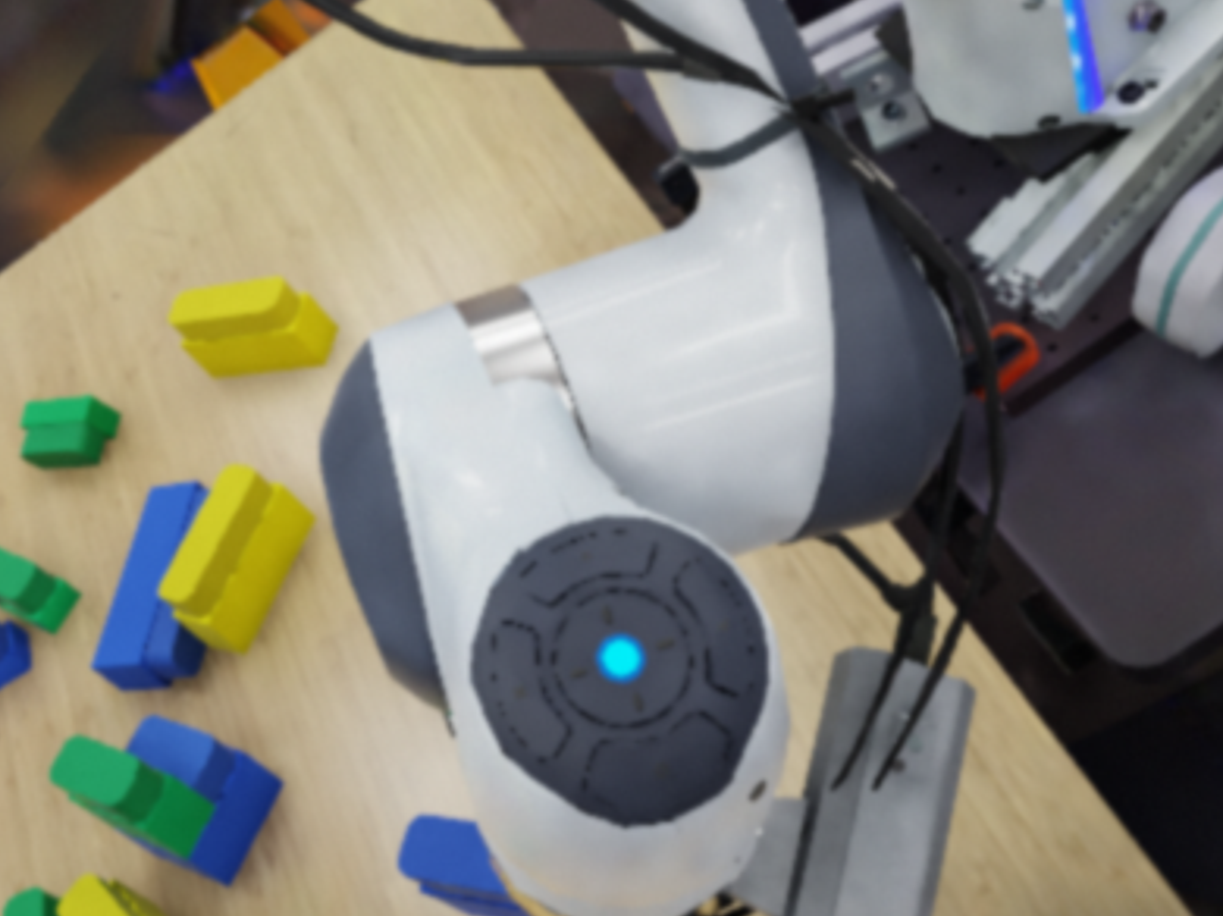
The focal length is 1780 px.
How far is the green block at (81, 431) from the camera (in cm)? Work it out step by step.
Actual size ~ 6.4 cm
Endpoints: (25, 435), (115, 429)
Apparent size = sqrt((115 - 25)**2 + (435 - 429)**2) = 90 px
Distance from the camera = focal length * actual size / apparent size = 1780 * 6.4 / 90 = 126.6 cm
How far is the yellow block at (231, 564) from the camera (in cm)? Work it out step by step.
Actual size ~ 10.0 cm
Endpoints: (194, 634), (276, 483)
Apparent size = sqrt((276 - 194)**2 + (634 - 483)**2) = 172 px
Distance from the camera = focal length * actual size / apparent size = 1780 * 10.0 / 172 = 103.5 cm
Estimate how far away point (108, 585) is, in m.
1.140
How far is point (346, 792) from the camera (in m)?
0.945
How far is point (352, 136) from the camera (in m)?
1.274
